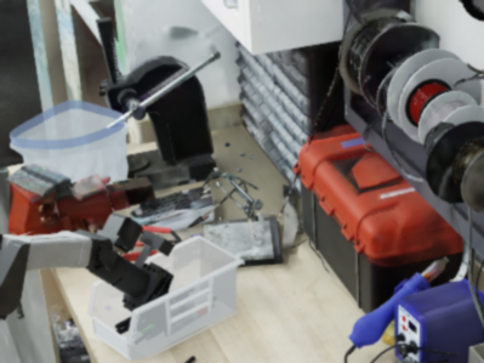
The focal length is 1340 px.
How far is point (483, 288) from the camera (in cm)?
271.0
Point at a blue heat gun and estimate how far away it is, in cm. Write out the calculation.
Location: (364, 330)
Edge pixels: (347, 351), (438, 259)
Size in pixels = sqrt((438 - 347)^2 + (351 - 259)^2) = 129 px
Physical size ≈ 24.5 cm
Distance = focal length * physical size / size in pixels = 1340 * 24.5 / 129 = 254.5 cm
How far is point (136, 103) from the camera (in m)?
2.978
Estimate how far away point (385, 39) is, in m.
2.616
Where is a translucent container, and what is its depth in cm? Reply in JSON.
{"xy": [210, 277], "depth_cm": 259.0}
